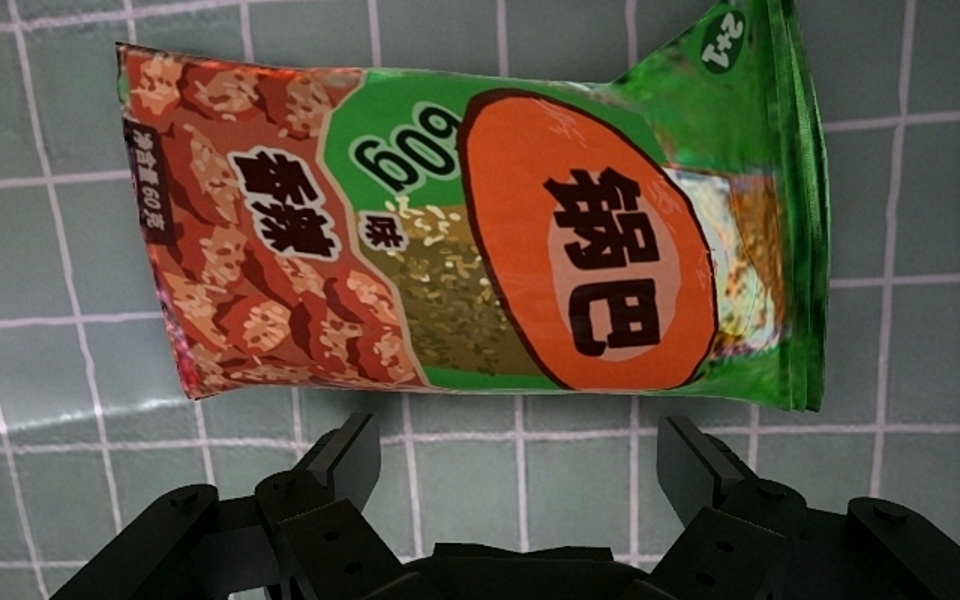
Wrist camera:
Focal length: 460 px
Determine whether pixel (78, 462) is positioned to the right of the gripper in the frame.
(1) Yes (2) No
(2) No
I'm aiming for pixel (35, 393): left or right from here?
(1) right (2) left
(2) left
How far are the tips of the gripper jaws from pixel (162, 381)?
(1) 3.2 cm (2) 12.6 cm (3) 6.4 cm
(2) 12.6 cm
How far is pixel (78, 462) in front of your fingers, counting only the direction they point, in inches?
0.4 in
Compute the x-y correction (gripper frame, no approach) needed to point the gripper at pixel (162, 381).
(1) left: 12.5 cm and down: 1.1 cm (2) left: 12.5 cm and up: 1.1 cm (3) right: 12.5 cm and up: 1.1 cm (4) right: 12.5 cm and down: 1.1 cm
(2) left: 12.5 cm and up: 1.1 cm
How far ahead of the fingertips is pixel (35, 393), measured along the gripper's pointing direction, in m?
0.011 m
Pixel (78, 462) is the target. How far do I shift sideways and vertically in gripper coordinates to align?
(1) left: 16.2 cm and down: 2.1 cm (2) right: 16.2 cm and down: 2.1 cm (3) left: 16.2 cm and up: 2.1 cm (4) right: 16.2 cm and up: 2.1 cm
(1) left: 16.2 cm and down: 2.1 cm
